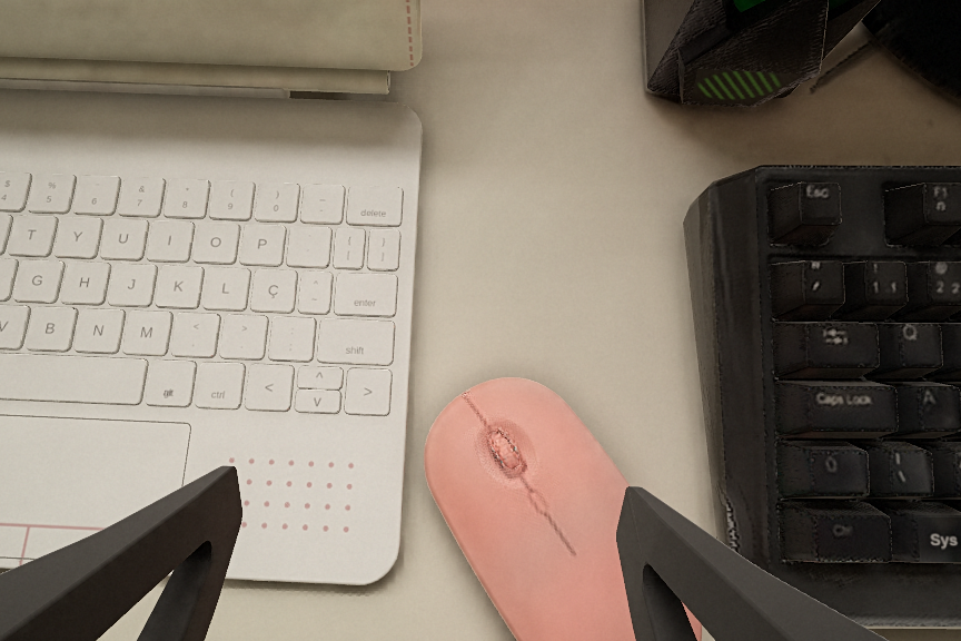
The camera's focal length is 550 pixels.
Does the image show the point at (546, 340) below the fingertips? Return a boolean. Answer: False.
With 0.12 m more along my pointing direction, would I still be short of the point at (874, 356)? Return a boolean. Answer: False
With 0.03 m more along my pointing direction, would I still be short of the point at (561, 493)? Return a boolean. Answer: True
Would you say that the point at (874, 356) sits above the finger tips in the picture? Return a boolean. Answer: True.
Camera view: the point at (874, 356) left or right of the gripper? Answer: Right.
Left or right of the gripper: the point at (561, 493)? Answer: Right.
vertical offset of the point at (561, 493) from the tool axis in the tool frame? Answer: Down: 0.040 m.
